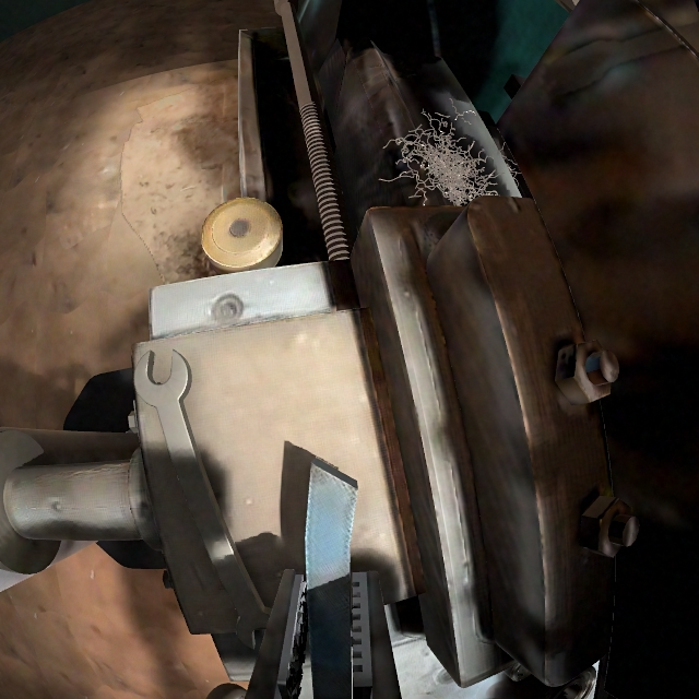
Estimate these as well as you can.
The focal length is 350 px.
Question: I'd like the distance from the camera to the small steel spanner at (178, 426).
Answer: 11.0cm

Question: I'd like the distance from the camera to the spot at pixel (38, 597).
Answer: 57.0cm

Question: I'd like the distance from the camera to the spot at pixel (152, 199).
Answer: 90.7cm

